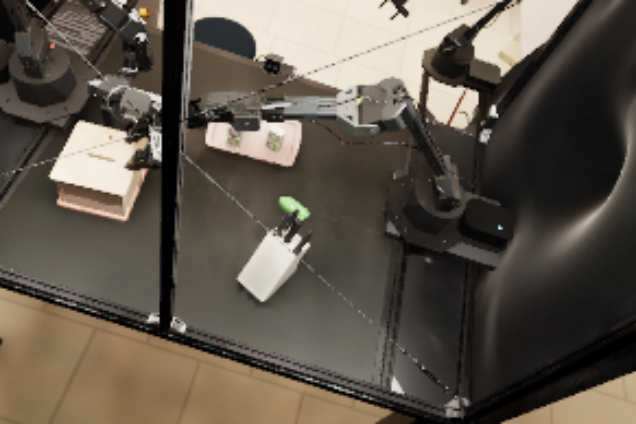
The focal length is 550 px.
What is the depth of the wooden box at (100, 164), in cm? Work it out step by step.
Real size ≈ 18.2 cm
Endpoints: (88, 213), (109, 129)
Apparent size = √((109 - 88)² + (213 - 129)²) = 87 px
Distance from the camera = focal length · real size / apparent size = 550 · 18.2 / 87 = 115.1 cm
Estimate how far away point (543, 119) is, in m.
1.217
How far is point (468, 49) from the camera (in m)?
1.581
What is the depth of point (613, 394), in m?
2.005
